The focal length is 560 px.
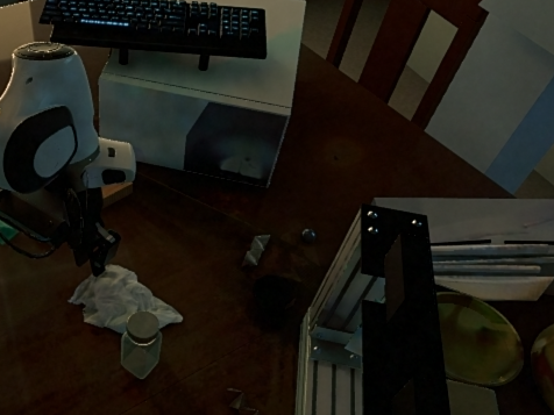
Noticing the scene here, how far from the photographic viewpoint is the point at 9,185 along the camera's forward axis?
22.12 inches

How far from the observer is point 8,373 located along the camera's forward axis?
0.714 metres

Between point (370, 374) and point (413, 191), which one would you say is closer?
point (370, 374)

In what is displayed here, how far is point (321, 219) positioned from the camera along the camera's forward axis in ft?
3.500

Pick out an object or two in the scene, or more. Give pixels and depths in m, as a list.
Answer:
- black backlit keyboard (144,22): 0.972 m

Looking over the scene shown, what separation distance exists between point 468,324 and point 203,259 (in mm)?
429

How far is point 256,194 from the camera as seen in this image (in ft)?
3.525

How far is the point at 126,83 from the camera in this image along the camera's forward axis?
0.951 metres

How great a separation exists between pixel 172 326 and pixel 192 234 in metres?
0.192

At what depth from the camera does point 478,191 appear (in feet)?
3.981

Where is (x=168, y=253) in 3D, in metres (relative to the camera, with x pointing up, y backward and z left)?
(-0.078, -0.929, 0.183)

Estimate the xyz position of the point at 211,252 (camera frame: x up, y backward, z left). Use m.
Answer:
(-0.077, -0.953, 0.113)

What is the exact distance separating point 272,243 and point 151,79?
35.2 centimetres

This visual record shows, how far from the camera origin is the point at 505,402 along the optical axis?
886 mm

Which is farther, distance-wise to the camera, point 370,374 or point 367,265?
point 367,265

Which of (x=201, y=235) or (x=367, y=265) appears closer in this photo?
(x=367, y=265)

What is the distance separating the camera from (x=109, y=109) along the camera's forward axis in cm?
98.7

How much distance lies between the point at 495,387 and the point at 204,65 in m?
0.690
